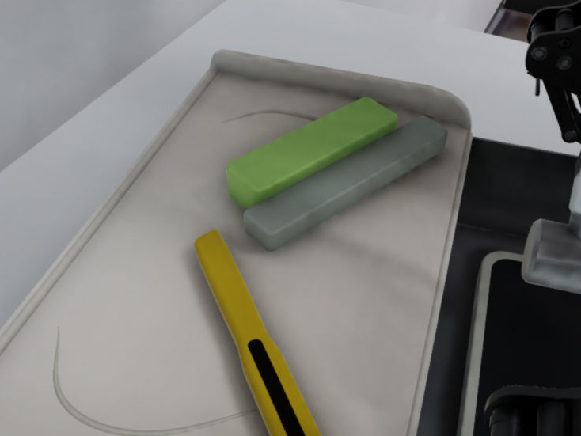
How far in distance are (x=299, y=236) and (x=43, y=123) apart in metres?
0.242

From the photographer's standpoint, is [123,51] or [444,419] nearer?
[444,419]

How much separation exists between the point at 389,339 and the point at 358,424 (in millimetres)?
35

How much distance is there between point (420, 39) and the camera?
519 millimetres

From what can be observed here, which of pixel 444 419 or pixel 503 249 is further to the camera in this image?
pixel 503 249

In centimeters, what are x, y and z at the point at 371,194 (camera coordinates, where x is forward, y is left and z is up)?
(26.7, -3.4, 1.0)

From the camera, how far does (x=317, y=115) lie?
12.11 inches

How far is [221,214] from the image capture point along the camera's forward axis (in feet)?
0.841

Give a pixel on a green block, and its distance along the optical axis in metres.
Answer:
(350, 137), 0.268 metres

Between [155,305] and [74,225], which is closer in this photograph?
[155,305]

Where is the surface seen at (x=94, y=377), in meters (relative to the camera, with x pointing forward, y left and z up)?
(0.201, 0.061, -0.050)

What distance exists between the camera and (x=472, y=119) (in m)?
0.436

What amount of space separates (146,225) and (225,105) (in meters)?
0.087

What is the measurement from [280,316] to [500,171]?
0.162 metres

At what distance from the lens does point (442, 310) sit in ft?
1.010

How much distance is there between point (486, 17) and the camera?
2029 mm

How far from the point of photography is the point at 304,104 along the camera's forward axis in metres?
0.315

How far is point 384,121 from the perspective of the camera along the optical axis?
0.277m
